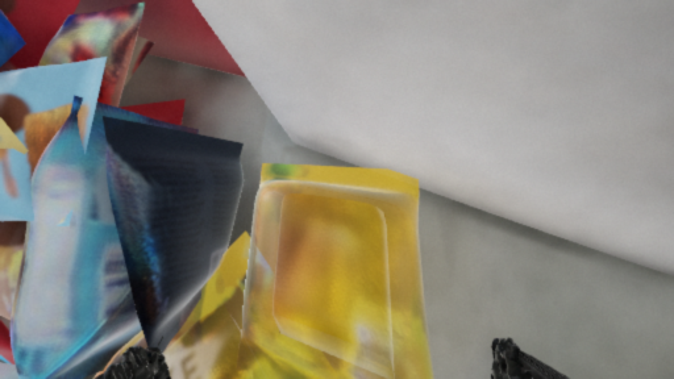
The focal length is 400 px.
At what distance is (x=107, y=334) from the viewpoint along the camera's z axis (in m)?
0.137

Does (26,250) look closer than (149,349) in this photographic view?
No

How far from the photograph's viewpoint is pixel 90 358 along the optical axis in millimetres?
149

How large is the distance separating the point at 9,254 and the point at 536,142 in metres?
0.174

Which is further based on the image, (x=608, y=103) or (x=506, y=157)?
(x=506, y=157)

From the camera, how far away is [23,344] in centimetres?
12.2

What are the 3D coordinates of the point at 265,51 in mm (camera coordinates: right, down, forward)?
(-22, -42, 122)

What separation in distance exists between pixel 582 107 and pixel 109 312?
0.147 meters

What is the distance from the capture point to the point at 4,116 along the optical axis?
0.424ft

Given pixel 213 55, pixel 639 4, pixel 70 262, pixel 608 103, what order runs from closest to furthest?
pixel 639 4 < pixel 608 103 < pixel 70 262 < pixel 213 55

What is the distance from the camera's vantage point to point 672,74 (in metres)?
0.068

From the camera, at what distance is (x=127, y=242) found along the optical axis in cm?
11.6

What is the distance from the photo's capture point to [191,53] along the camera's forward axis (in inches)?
8.24

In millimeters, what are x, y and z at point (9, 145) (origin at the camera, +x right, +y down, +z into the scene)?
(-102, -14, 127)

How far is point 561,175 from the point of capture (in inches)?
4.55

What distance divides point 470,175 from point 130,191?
0.363 feet

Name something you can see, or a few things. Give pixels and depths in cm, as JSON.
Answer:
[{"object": "snack packet", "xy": [44, 104], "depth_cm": 13.3}]

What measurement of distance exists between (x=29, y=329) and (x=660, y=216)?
187mm
